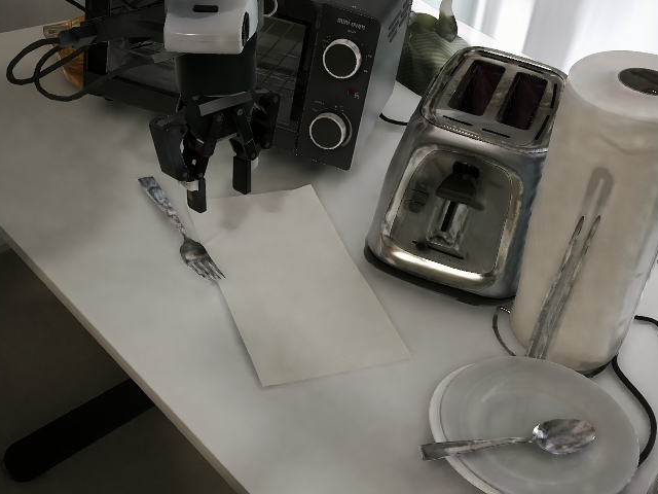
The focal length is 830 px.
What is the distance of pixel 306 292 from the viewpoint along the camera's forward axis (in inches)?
33.22

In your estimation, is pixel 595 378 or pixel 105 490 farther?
pixel 105 490

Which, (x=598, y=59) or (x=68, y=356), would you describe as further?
(x=68, y=356)

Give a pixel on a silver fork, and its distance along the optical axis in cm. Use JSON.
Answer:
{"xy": [192, 247], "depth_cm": 87.0}

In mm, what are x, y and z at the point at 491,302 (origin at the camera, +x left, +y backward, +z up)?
(-166, -847, -56)

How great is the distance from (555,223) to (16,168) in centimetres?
59.5

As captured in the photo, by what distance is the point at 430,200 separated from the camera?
82.4cm

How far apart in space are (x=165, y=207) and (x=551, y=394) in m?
0.447

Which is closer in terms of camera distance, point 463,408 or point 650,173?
point 650,173

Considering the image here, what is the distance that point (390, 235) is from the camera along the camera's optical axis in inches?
33.81

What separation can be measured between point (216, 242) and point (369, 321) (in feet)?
0.620

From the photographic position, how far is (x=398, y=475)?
68.5cm

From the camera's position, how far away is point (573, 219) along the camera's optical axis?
2.322 feet

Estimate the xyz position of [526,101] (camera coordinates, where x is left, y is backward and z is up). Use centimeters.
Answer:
(-22.2, -93.2, 16.3)

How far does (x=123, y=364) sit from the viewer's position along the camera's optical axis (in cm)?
74.7

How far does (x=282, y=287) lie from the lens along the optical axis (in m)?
0.845

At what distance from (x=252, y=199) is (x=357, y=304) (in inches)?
7.76

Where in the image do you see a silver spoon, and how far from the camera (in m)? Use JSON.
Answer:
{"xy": [562, 436], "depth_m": 0.722}

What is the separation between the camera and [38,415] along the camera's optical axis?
159.5cm
